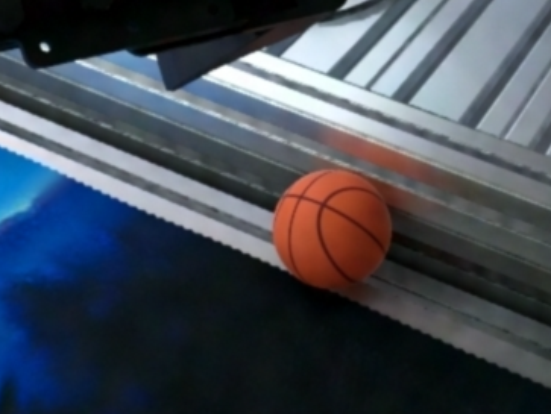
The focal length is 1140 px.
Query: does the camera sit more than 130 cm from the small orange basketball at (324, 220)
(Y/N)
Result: N
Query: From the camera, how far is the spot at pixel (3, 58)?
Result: The z-distance from the camera to the spot at pixel (3, 58) is 70.1 cm.
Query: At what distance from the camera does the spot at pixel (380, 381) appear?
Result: Looking through the camera, the spot at pixel (380, 381) is about 56.4 cm away.
